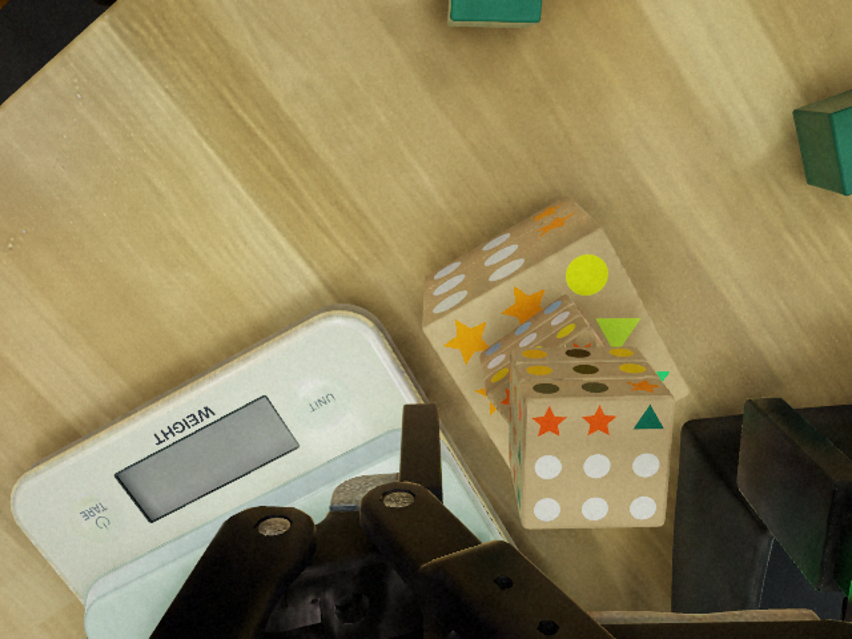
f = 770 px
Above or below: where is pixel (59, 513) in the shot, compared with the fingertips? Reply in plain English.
In the shot, pixel (59, 513) is below the fingertips.

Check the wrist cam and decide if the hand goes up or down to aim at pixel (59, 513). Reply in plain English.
Going by the hand-eye camera, the hand must shift toward pixel (59, 513) down.

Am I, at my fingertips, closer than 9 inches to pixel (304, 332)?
yes

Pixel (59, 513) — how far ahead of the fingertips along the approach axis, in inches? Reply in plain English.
Counting only the direction the gripper points, pixel (59, 513) is ahead of the jaw tips by 3.2 inches.

